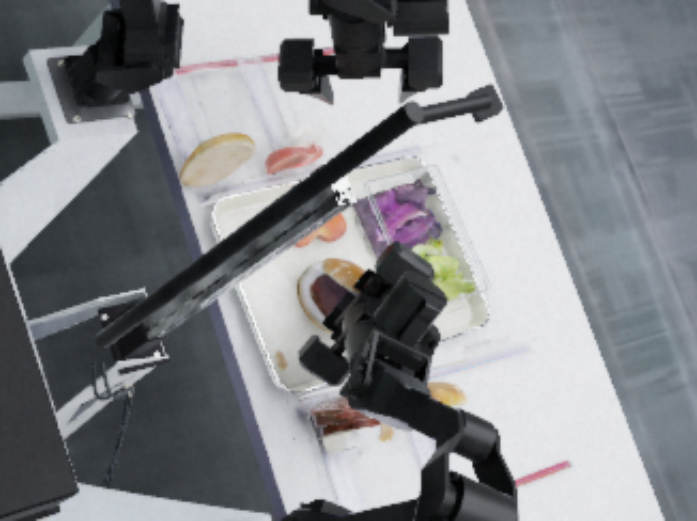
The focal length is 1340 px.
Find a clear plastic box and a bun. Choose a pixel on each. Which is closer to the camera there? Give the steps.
Clear plastic box: at (465, 246), depth: about 181.5 cm
Bun: at (208, 165), depth: about 160.9 cm
Comparison: 160.9 < 181.5
Answer: bun
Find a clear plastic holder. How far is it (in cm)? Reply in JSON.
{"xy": [255, 67], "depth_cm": 176.8}
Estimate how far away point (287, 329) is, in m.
1.642
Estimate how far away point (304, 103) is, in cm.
180.2
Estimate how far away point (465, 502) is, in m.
1.145
